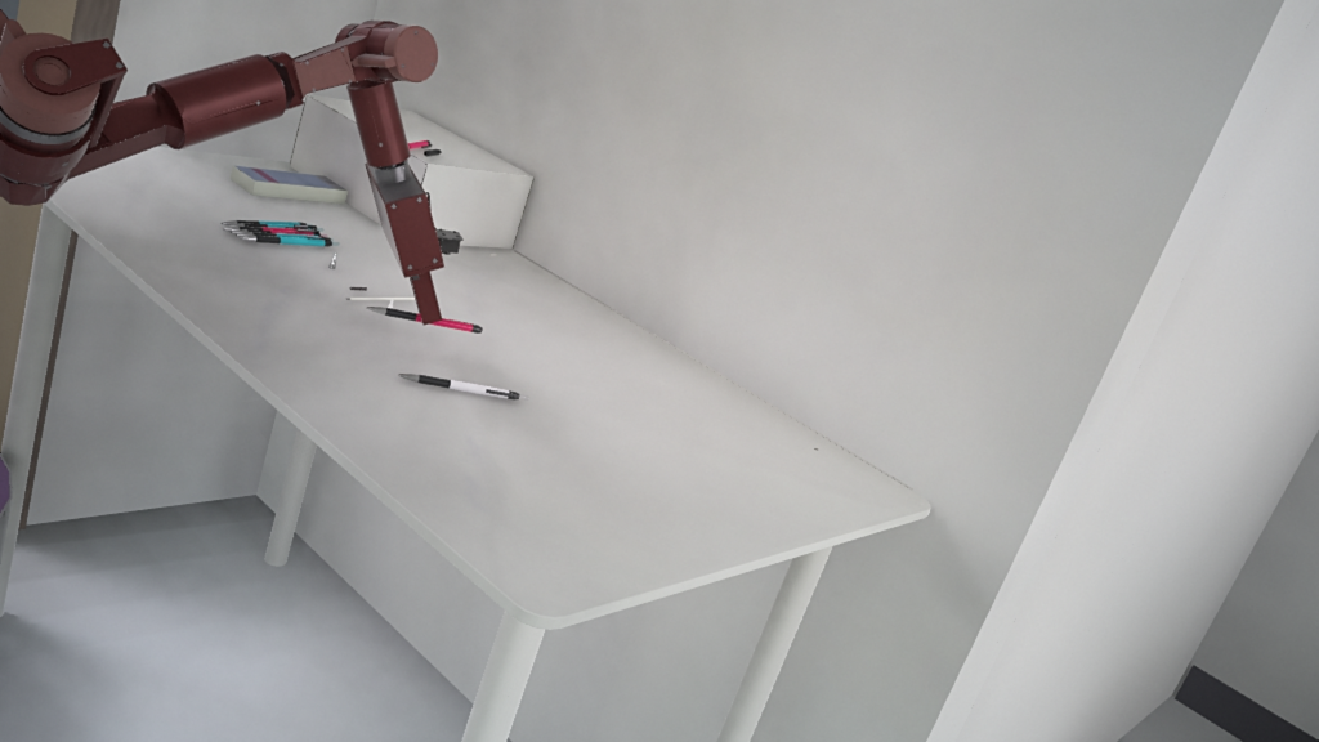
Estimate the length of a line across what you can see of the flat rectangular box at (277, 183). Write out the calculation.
Actual size: about 17.1 cm
Edges: (229, 178), (347, 192)
Apparent size = sqrt((347 - 229)^2 + (192 - 178)^2) = 119 px
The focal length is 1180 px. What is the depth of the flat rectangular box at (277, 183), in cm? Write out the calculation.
Depth = focal length * actual size / apparent size = 1180 * 17.1 / 119 = 169.6 cm
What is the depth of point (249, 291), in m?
1.345
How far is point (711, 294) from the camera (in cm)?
164.7
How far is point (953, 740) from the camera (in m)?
1.559
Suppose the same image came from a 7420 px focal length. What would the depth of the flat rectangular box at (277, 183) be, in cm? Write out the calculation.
Depth = focal length * actual size / apparent size = 7420 * 17.1 / 119 = 1066.2 cm
